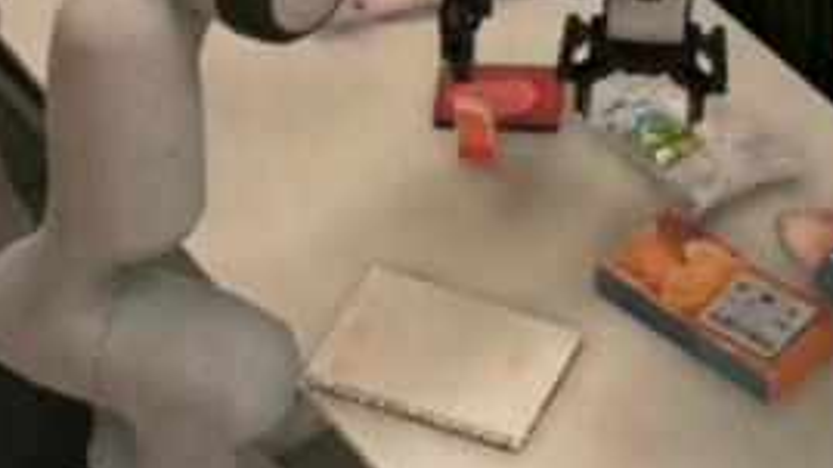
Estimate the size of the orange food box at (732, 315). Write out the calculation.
True span ≈ 21.3 cm
Endpoints: (619, 241), (810, 366)
Apparent span = sqrt((810 - 619)^2 + (366 - 241)^2) = 228 px
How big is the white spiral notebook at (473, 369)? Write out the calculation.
True span ≈ 21.3 cm
Endpoints: (336, 325), (553, 395)
Apparent span = sqrt((553 - 336)^2 + (395 - 325)^2) = 228 px
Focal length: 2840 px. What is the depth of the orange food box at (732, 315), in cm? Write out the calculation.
Depth = focal length * true span / apparent span = 2840 * 21.3 / 228 = 265.3 cm
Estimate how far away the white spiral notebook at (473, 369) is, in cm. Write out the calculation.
Depth = focal length * true span / apparent span = 2840 * 21.3 / 228 = 265.3 cm
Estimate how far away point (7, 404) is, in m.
2.722
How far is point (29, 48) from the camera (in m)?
2.843
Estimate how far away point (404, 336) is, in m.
2.545
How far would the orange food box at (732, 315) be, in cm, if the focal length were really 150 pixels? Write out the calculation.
Depth = focal length * true span / apparent span = 150 * 21.3 / 228 = 14.0 cm
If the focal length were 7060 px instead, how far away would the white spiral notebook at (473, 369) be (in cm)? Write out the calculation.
Depth = focal length * true span / apparent span = 7060 * 21.3 / 228 = 659.6 cm
